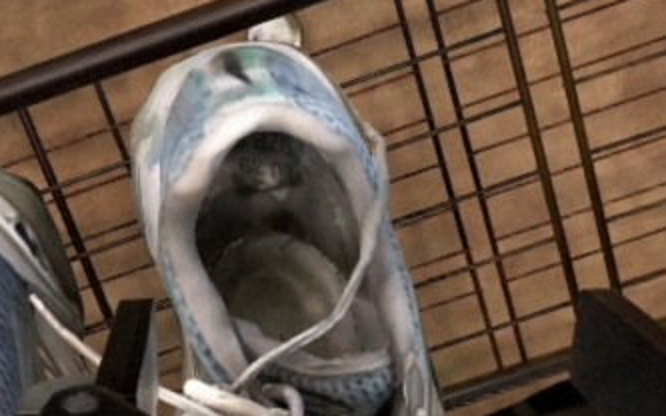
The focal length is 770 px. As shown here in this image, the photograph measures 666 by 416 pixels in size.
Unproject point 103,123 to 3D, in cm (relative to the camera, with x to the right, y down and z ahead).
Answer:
(-18.4, -6.7, 59.6)

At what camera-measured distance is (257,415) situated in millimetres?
196

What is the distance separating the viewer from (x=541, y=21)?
0.629 metres

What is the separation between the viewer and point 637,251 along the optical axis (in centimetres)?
68.9

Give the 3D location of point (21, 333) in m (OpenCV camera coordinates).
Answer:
(-0.106, 0.043, 0.251)

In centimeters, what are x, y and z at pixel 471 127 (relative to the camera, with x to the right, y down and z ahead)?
(10.9, -6.5, 64.2)

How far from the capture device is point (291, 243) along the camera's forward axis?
0.896ft

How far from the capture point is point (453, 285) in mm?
672

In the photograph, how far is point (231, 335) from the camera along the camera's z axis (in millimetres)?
228

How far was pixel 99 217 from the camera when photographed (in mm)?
613

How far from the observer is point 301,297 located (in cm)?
28.8

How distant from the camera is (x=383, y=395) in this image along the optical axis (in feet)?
0.726
